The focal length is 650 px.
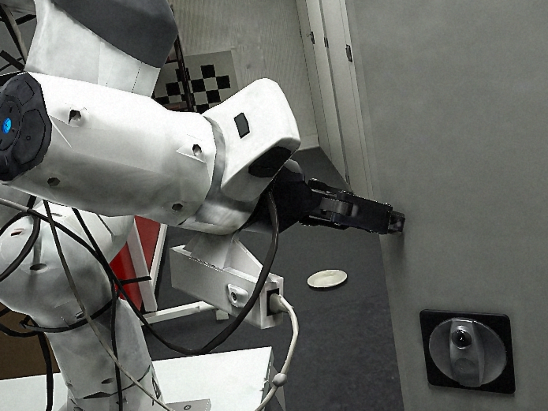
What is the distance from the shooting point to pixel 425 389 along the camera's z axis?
26.31 inches

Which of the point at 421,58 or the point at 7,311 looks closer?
the point at 421,58

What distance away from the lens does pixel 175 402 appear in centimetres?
105.0

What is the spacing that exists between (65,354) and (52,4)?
47.0 centimetres

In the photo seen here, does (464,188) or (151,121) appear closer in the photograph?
(151,121)

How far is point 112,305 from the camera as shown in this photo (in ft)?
2.55

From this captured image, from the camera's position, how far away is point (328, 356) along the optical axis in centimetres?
251.9

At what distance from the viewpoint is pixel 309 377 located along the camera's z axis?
241.0 centimetres

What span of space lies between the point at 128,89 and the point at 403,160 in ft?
0.81

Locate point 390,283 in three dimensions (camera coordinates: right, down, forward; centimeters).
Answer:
(11.6, 7.7, 64.1)

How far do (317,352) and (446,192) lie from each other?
2.07 meters

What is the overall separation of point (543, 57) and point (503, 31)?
0.124 feet

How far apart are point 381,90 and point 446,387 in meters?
0.31

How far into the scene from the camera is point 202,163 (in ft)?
1.53

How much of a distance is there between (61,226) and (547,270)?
49.4 cm

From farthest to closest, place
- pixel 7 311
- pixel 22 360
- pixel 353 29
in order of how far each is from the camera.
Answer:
pixel 22 360
pixel 7 311
pixel 353 29

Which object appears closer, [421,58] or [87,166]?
[87,166]

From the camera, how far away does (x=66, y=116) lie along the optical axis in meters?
0.41

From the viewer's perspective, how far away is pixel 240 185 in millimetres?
480

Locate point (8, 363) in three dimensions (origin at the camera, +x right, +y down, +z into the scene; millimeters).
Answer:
(-833, 496, 2141)

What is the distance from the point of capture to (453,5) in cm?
51.7

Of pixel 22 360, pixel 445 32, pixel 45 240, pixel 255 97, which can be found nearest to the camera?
pixel 255 97

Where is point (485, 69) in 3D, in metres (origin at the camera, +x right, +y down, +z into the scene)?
(0.173, -0.112, 0.523)
